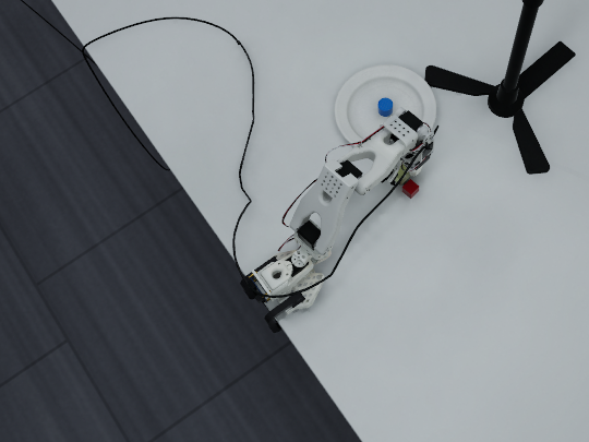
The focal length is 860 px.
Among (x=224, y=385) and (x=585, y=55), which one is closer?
(x=585, y=55)

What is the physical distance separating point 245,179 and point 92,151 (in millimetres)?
985

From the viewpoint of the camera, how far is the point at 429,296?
4.447 feet

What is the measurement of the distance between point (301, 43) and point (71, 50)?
3.660 ft

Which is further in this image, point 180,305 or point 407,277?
point 180,305

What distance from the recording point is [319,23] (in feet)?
5.075

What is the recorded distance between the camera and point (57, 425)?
2.076 metres

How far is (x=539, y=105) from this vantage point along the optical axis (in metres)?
1.448

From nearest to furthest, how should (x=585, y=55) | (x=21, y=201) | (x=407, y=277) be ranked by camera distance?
(x=407, y=277) → (x=585, y=55) → (x=21, y=201)

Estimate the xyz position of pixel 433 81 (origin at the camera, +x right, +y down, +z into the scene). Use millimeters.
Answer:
(239, -240, 1475)

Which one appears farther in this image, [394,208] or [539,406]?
[394,208]

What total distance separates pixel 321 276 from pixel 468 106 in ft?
1.294

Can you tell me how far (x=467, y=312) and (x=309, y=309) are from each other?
24.7 centimetres

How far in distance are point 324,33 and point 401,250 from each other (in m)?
0.429

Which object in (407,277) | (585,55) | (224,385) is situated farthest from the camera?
(224,385)

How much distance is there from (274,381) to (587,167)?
962 millimetres

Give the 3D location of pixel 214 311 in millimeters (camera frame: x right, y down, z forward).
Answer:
(-196, 222, 2132)

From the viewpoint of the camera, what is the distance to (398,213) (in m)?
1.408

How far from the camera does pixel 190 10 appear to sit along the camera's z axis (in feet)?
5.197

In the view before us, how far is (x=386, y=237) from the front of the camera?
4.579ft

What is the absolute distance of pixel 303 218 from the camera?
1253 millimetres

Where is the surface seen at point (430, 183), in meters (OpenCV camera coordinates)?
(0.224, -0.061, 1.420)

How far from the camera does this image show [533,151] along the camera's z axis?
1412 mm
